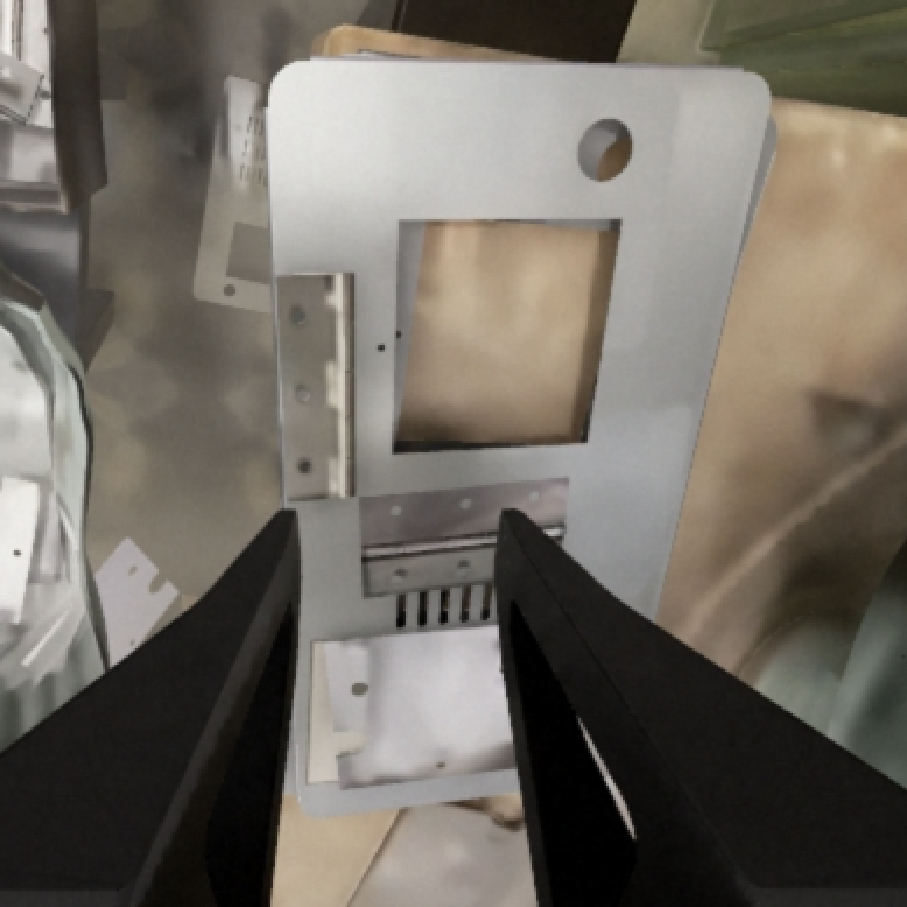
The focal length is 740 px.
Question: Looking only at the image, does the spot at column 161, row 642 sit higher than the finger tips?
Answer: No.

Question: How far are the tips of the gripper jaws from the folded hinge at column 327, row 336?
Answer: 103 millimeters.

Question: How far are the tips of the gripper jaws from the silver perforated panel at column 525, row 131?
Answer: 132 millimeters.

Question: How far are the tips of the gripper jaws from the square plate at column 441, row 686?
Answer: 171 millimeters.

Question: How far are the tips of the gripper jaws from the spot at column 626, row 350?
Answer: 141 millimeters.

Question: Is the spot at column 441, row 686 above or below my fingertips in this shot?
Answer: Below.

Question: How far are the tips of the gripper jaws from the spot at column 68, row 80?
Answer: 268 millimeters.

